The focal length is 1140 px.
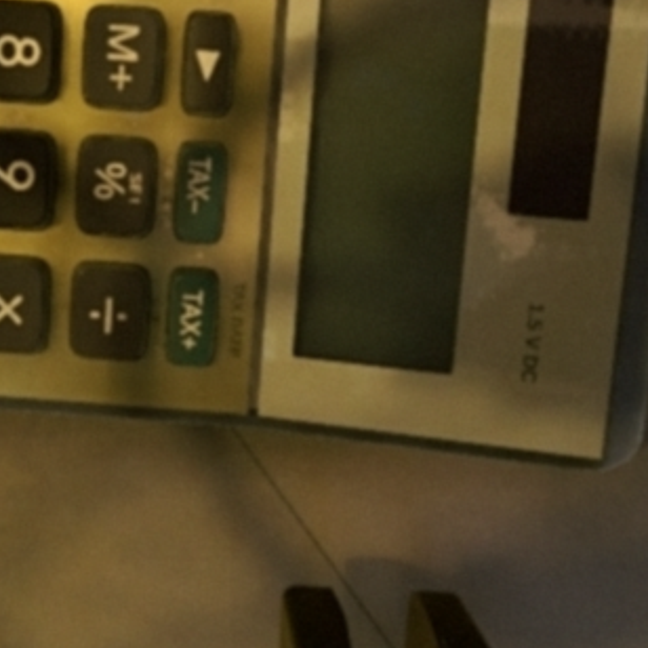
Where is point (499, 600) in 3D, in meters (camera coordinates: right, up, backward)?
(0.028, -0.045, -0.191)

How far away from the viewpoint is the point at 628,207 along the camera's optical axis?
152 millimetres

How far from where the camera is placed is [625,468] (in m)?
0.189

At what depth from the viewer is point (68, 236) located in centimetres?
15.9

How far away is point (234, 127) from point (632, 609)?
0.104 metres

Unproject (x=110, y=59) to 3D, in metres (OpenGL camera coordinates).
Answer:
(-0.029, 0.036, -0.152)

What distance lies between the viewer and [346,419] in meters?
0.163

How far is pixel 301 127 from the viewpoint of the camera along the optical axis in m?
0.157

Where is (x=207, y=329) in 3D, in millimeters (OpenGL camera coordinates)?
(-16, -1, -159)

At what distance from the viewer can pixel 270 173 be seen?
0.160m

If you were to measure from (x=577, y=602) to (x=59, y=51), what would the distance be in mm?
120

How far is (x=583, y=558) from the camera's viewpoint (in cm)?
19.1

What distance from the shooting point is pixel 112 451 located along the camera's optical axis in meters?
0.180

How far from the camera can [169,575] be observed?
18.5 cm
